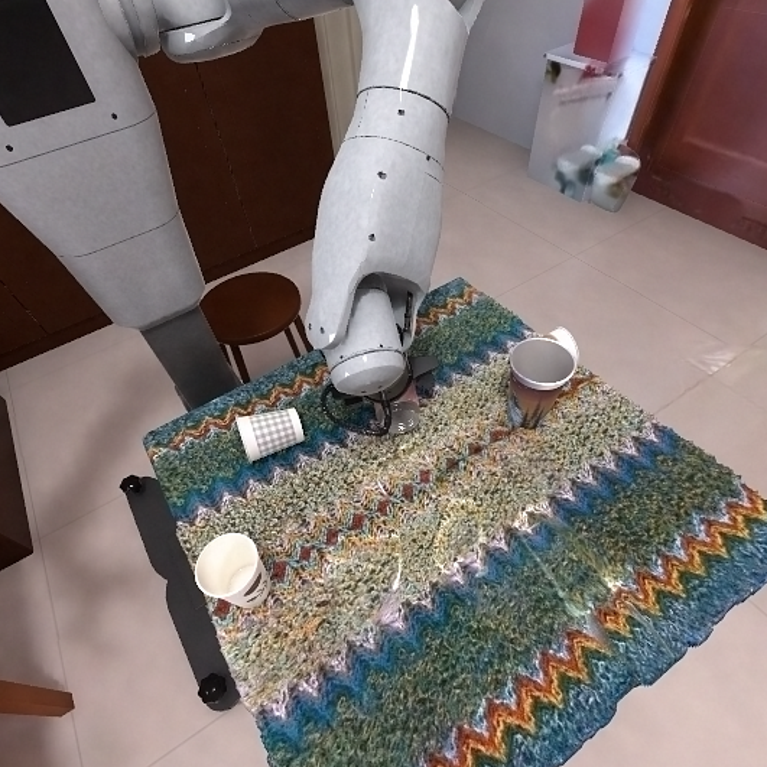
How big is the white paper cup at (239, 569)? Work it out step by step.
True size ≈ 9.5 cm
Edges: (199, 555), (270, 580)
Size in pixels = sqrt((270 - 199)^2 + (580 - 555)^2) = 75 px
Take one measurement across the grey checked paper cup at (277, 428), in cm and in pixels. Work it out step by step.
True size ≈ 8.6 cm
Edges: (242, 439), (300, 422)
Size in pixels = sqrt((300 - 242)^2 + (439 - 422)^2) = 60 px
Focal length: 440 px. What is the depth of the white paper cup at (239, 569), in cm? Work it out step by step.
Depth = focal length * true size / size in pixels = 440 * 9.5 / 75 = 55.7 cm
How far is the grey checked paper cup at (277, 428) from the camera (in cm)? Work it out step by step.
Depth = focal length * true size / size in pixels = 440 * 8.6 / 60 = 63.1 cm
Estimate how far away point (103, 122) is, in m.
0.48
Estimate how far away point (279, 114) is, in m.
1.84
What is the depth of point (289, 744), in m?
0.48
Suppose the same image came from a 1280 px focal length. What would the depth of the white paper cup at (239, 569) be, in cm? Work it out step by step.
Depth = focal length * true size / size in pixels = 1280 * 9.5 / 75 = 162.1 cm
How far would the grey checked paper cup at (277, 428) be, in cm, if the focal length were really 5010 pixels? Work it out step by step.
Depth = focal length * true size / size in pixels = 5010 * 8.6 / 60 = 718.1 cm
